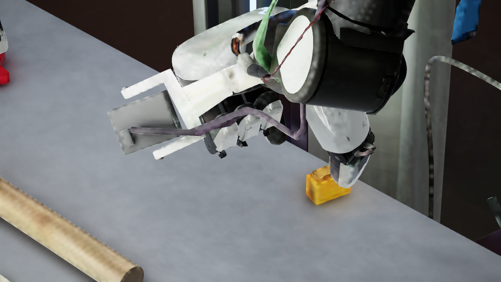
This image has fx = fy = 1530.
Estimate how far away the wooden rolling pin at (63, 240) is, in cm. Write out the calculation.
Actual size ≈ 2.6 cm
Endpoints: (55, 253), (74, 224)
Size in the image = √((74 - 55)² + (253 - 224)²) = 35 px
Distance from the camera = focal length × actual size / size in the image = 1530 × 2.6 / 35 = 113.7 cm
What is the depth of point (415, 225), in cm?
117.8
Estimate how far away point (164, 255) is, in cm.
115.3
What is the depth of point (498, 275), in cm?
113.2
